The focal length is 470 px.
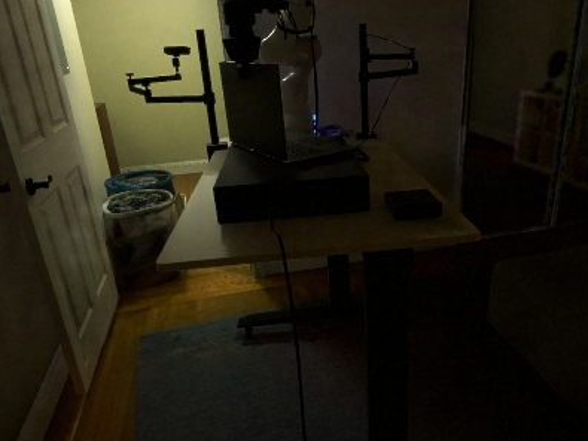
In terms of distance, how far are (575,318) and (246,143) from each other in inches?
43.90

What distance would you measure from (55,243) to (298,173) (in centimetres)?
124.9

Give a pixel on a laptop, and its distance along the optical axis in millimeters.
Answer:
(250, 112), 1248 millimeters

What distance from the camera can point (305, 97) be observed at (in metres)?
1.84

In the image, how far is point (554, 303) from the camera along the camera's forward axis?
4.660 feet

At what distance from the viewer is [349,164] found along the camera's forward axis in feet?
3.81

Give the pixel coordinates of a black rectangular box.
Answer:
(310,185)

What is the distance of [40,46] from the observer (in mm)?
2075

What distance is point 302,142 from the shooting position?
1.37 meters

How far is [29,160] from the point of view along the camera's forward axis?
1781 mm

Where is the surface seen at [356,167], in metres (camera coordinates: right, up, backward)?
(0.157, 0.130, -1.130)

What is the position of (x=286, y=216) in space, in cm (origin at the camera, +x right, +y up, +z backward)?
(-1.2, 0.9, -108.9)

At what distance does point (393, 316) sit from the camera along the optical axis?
1.06 m

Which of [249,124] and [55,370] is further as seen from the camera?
[55,370]

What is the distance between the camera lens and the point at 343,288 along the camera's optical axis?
2.23 m

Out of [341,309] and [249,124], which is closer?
[249,124]

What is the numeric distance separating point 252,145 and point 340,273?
106.4 centimetres

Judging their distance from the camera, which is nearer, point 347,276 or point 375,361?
point 375,361

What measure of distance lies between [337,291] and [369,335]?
1156 mm
